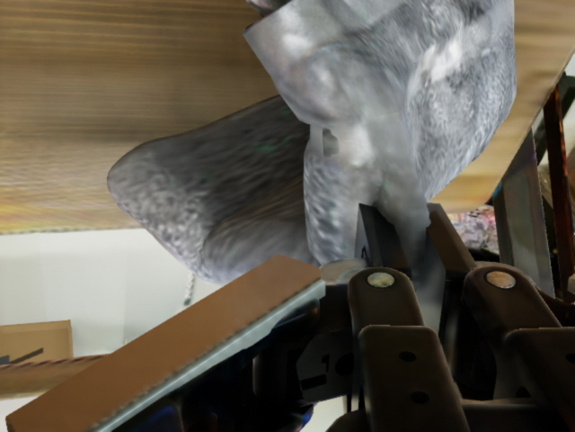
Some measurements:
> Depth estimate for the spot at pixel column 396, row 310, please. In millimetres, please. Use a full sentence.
Seen from the camera, the spot at pixel column 396, row 310 lies at a depth of 115 millimetres.
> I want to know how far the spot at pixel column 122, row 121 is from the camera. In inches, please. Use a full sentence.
Measured from the camera, the spot at pixel column 122, row 121 is 13.1 inches away.
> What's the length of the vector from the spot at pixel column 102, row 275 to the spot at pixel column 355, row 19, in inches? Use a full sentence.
The straight-line distance between the spot at pixel column 102, row 275 and the spot at pixel column 355, row 19 is 56.2 inches.
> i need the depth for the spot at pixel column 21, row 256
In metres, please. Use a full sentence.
The depth of the spot at pixel column 21, row 256 is 1.406 metres.
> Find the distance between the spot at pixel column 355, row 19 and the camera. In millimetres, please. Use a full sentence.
The spot at pixel column 355, row 19 sits 172 millimetres from the camera.
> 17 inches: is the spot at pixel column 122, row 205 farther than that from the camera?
no
